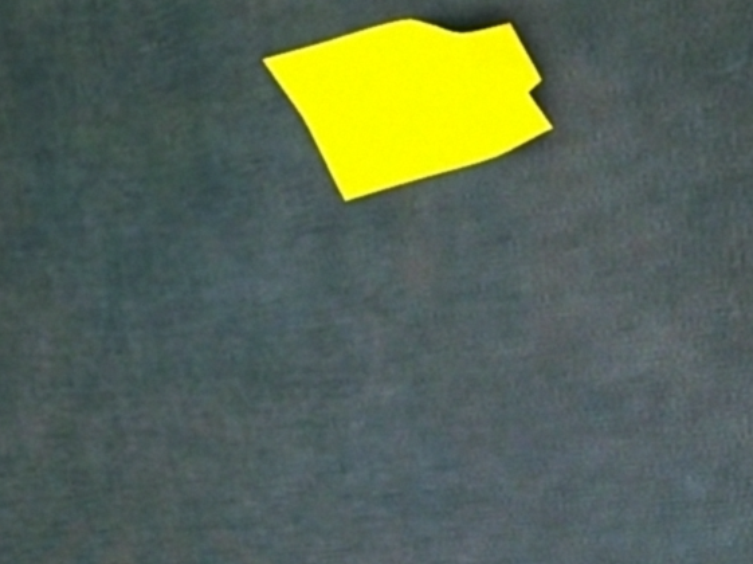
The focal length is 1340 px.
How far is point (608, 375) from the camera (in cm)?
41.5
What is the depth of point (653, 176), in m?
0.39
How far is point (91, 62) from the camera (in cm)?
37.7
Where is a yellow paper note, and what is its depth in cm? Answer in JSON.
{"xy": [451, 116], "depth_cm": 38.2}
